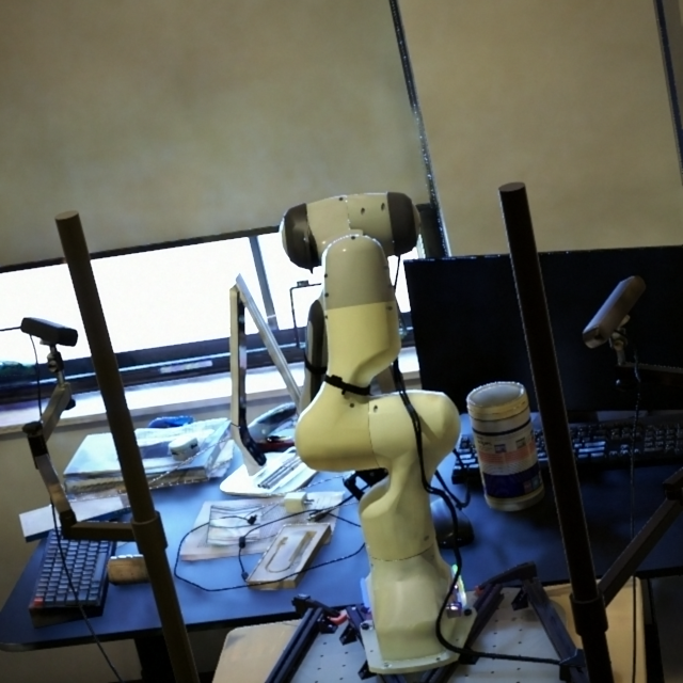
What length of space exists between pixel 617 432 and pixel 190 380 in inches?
42.82

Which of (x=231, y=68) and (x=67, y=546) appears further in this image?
(x=231, y=68)

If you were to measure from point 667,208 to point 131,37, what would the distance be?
1133mm

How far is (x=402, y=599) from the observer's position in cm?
320.9

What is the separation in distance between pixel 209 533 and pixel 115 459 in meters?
0.424

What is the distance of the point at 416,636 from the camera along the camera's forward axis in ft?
10.448

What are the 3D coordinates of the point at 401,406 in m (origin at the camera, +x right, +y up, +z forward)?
(0.091, -0.097, 3.158)

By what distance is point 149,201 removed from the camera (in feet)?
14.409

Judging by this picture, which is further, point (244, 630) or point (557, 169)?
point (557, 169)

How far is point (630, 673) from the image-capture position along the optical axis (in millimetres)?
3117

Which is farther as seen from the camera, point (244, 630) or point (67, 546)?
point (67, 546)

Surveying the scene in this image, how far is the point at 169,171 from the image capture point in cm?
436.0

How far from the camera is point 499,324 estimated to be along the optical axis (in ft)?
12.759

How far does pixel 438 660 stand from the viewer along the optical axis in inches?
125.88

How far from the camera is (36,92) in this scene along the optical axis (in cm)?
433.8

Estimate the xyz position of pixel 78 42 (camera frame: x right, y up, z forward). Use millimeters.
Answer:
(-537, 611, 4283)

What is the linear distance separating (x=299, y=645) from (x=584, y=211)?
1261mm
